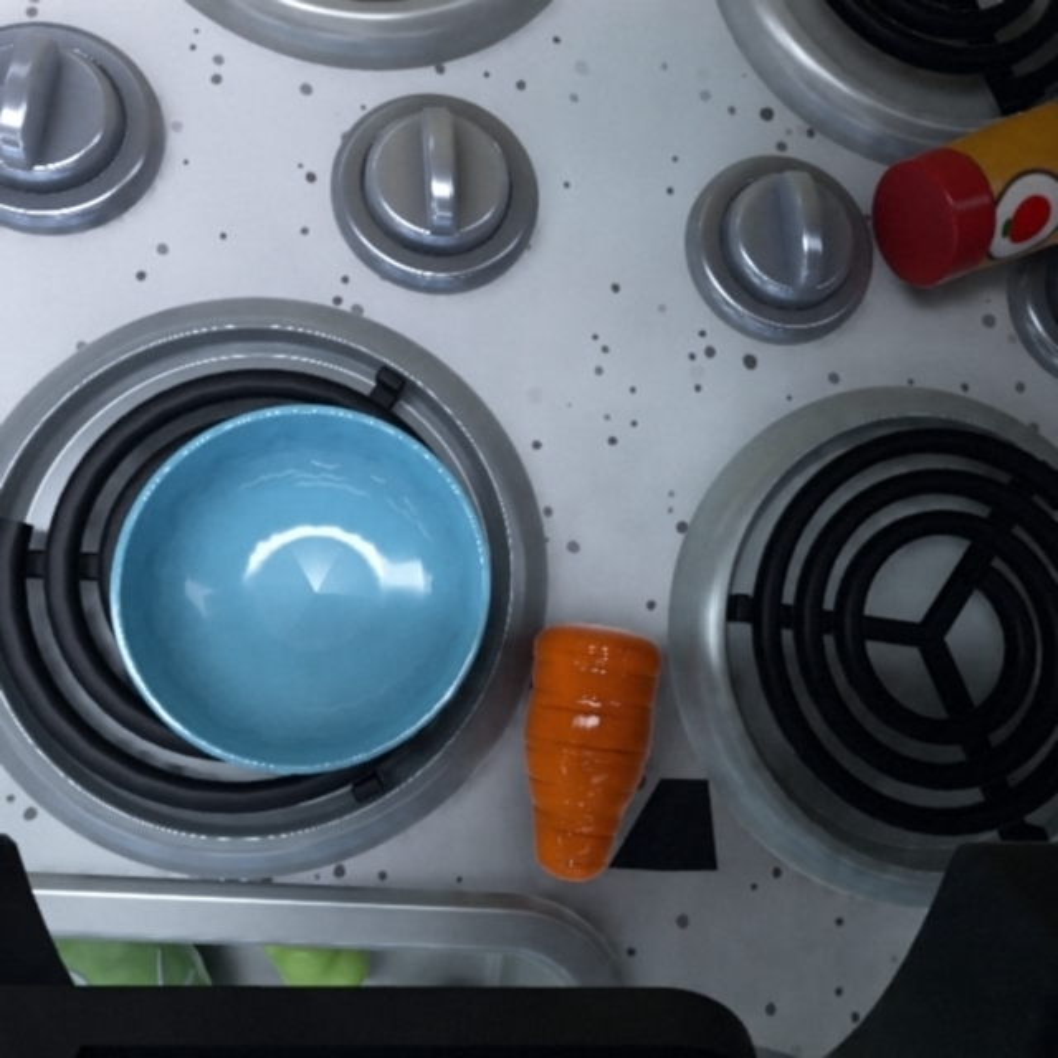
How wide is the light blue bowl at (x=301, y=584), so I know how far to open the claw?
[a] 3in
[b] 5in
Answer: [a] 3in
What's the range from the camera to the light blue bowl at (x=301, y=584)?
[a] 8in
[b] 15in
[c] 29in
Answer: [a] 8in
